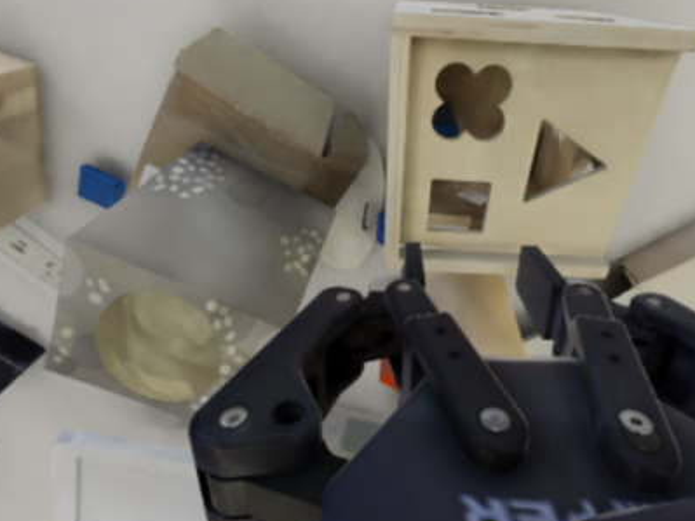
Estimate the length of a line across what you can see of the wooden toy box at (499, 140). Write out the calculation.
Physical size ≈ 13.8 cm
Endpoints: (388, 134), (644, 149)
Size in the image = √((644 − 388)² + (149 − 134)²) = 256 px
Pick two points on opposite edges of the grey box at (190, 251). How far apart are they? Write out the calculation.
Physical size ≈ 16.8 cm
Endpoints: (132, 400), (229, 155)
Size in the image = √((229 − 132)² + (400 − 155)²) = 264 px
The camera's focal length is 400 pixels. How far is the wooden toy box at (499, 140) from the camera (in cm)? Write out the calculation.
Depth = focal length × physical size ÷ size in the image = 400 × 13.8 ÷ 256 = 21.6 cm
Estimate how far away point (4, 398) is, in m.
0.532
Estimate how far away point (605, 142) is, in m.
0.213
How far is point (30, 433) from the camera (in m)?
0.574
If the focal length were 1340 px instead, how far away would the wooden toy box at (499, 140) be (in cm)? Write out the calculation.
Depth = focal length × physical size ÷ size in the image = 1340 × 13.8 ÷ 256 = 72.2 cm
